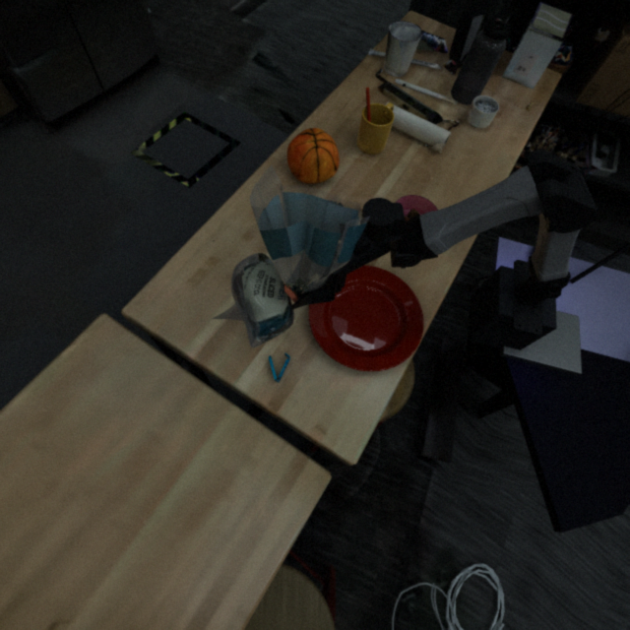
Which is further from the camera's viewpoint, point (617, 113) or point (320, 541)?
point (617, 113)

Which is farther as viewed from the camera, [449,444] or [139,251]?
[139,251]

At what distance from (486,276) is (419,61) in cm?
121.8

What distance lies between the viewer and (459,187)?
107.4 centimetres

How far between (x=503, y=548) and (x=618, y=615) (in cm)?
46.7

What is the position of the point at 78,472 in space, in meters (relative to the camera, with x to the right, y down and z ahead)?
(-0.431, 0.286, 0.700)

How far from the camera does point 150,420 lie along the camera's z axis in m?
0.749

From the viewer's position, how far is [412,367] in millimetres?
1173

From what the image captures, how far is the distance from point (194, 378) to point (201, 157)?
1962 mm

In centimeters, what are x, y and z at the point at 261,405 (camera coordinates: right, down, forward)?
(-10.9, 18.3, 78.2)

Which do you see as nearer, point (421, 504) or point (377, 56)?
point (377, 56)

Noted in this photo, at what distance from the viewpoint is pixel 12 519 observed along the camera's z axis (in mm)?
661

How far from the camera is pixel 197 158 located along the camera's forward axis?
2.351m

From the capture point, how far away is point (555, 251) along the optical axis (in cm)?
72.0

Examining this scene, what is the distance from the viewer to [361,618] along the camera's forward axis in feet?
4.630

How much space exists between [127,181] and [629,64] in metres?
2.448

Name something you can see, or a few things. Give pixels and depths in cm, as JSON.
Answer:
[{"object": "white box", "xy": [529, 70], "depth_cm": 124.9}, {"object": "whitish grey cup", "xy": [399, 34], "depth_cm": 122.0}, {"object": "red plate", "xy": [383, 322], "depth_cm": 87.4}, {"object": "white container", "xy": [485, 114], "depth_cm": 113.4}, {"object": "white paper roll", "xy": [430, 134], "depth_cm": 109.5}]

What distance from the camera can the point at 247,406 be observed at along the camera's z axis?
5.637ft
